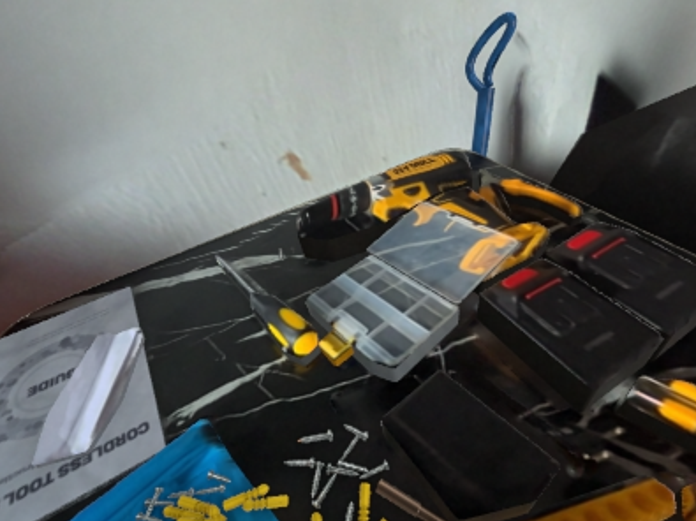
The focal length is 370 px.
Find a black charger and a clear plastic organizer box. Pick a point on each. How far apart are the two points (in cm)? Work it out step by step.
Black charger: at (471, 439), depth ~ 19.0 cm
Clear plastic organizer box: at (358, 319), depth ~ 26.4 cm
Gap across the image ~ 8.1 cm
Depth gap = 26.4 - 19.0 = 7.4 cm
Total distance = sqrt(gap across the image**2 + depth gap**2) = sqrt(8.1**2 + 7.4**2) = 11.0 cm
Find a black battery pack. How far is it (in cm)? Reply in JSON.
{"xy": [624, 264], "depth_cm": 25.3}
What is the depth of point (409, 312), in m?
0.263
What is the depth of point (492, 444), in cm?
18.7
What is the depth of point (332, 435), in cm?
22.3
